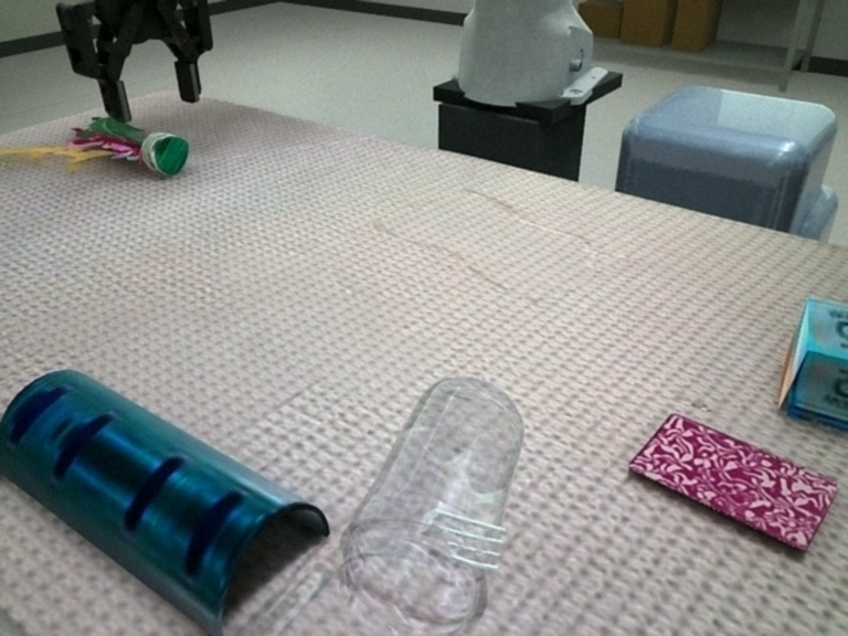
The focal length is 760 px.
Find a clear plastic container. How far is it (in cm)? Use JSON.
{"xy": [453, 458], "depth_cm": 31.6}
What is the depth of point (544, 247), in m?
0.610
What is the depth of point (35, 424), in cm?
37.2
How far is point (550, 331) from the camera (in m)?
0.504
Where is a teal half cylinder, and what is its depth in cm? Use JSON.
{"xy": [142, 505], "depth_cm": 32.8}
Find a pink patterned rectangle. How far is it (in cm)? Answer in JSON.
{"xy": [729, 484], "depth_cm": 37.5}
